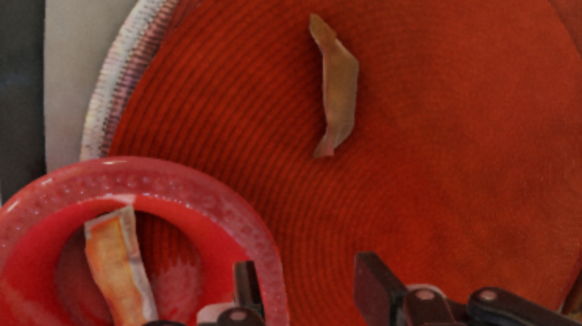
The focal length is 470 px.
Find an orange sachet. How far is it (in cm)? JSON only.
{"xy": [127, 283], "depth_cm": 22.5}
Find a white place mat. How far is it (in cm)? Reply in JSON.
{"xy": [110, 63], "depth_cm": 22.3}
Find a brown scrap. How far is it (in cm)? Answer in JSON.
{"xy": [344, 61], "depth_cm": 21.9}
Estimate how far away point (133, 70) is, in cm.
22.2
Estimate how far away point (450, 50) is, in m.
0.25
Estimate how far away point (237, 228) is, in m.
0.19
